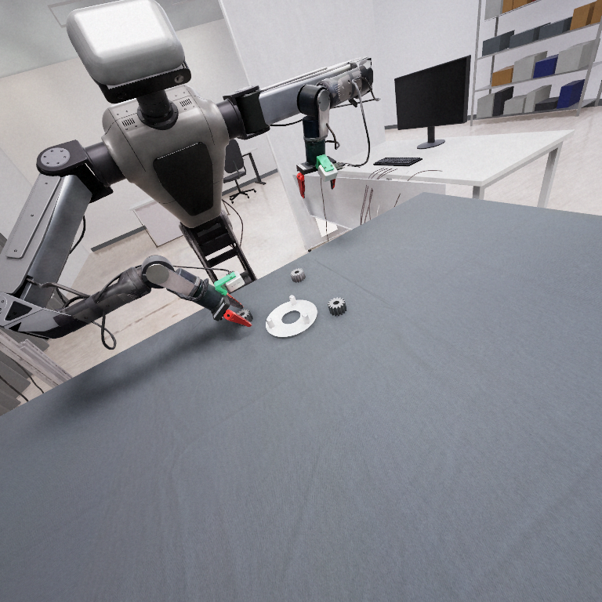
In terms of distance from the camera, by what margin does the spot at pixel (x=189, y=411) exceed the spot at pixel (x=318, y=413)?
8.5 centimetres.

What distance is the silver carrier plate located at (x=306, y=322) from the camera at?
64.6 centimetres.

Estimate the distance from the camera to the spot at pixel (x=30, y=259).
54.1 centimetres.

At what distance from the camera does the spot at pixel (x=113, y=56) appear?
48.4 centimetres.

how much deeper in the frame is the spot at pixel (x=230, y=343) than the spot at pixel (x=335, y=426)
24.6 centimetres.

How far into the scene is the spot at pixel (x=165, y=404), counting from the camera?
58.8 centimetres.

